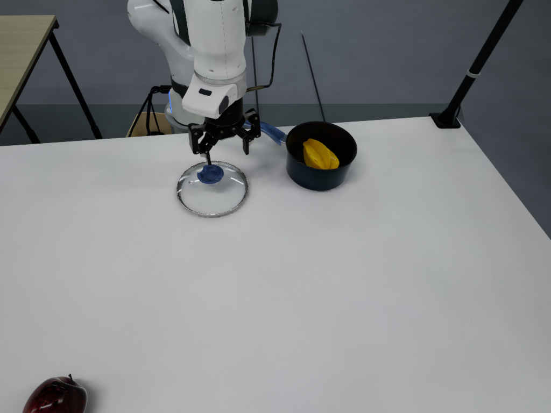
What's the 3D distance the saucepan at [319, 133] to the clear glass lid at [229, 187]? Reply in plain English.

Roughly 0.286 meters.

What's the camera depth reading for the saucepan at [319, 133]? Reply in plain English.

Estimated at 0.898 meters.

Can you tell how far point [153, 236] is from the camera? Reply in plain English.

It's about 0.740 meters away.

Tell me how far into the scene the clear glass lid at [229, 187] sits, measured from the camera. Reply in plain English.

It's 0.806 meters away.

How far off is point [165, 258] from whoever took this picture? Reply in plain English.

Approximately 0.710 meters.

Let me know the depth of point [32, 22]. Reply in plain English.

Point [32, 22] sits about 1.387 meters away.

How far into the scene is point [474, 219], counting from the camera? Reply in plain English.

Looks like 0.819 meters.

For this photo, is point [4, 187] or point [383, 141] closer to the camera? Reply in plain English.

The nearer one is point [4, 187].

